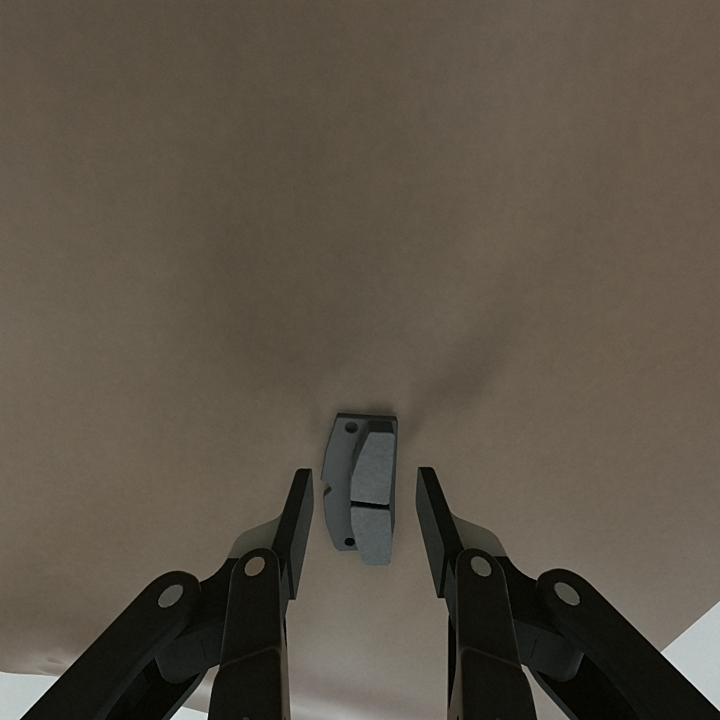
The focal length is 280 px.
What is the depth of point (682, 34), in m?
0.098
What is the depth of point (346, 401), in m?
0.141
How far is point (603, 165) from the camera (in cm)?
11.0
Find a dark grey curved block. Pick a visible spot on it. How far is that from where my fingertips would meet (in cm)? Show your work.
Where the fingertips would meet: at (364, 481), depth ≈ 12.1 cm
Dark grey curved block: at (364, 511), depth ≈ 14.1 cm
Forward = object depth − fingertip depth = 14.1 − 12.1 = 2.0 cm
Right of the fingertips ≈ 0.0 cm
Down from the fingertips ≈ 2.5 cm
Distance = √(forward² + right² + down²) = √(2.0² + 0.0² + 2.5²) = 3.2 cm
